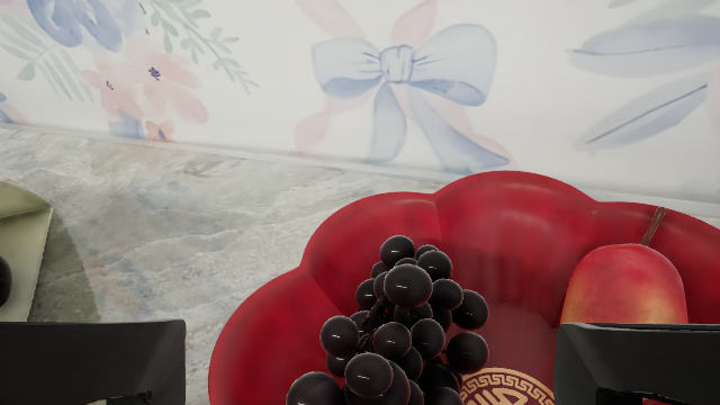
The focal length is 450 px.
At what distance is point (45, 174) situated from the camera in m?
0.423

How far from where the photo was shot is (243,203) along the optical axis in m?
0.356

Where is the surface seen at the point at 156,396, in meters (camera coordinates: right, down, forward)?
(-0.032, 0.031, 0.071)

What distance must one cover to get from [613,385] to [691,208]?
29.9cm

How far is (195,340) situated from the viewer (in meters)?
0.263

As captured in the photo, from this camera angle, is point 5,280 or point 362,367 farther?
point 5,280

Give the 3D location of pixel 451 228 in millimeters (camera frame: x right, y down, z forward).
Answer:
(53, 15, 262)

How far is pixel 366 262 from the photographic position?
10.08 inches

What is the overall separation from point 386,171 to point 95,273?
0.226 m

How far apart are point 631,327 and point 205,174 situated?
376mm

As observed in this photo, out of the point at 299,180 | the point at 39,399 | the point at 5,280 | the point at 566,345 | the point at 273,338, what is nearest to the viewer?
the point at 39,399

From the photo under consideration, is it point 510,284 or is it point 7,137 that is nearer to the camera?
point 510,284

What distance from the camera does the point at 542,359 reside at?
0.227m

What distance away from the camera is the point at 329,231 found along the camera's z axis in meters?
0.247

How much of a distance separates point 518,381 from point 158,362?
195 millimetres

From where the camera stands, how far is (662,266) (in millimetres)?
194

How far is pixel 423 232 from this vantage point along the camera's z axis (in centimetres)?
26.1
